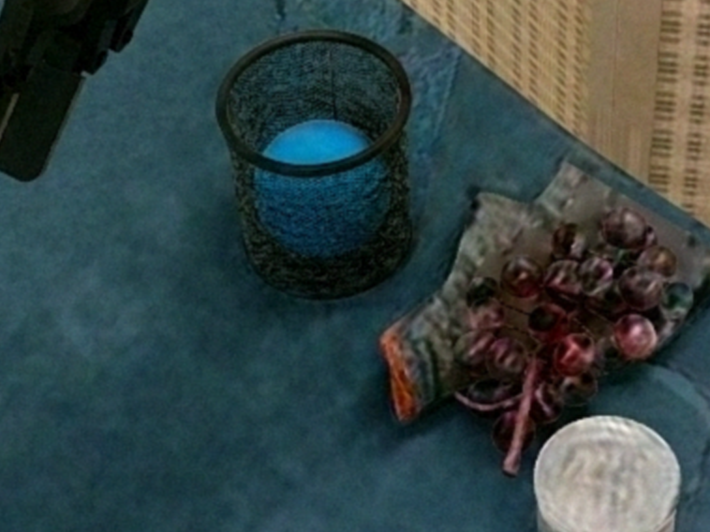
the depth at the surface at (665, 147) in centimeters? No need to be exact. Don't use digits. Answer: One hundred fifty-eight centimetres
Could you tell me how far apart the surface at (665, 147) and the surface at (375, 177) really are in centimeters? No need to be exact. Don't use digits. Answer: Seventy-seven centimetres
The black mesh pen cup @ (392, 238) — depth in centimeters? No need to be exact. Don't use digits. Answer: Ninety centimetres
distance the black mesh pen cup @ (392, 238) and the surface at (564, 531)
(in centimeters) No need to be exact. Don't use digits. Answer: Eighteen centimetres
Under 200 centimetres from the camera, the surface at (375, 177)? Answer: Yes
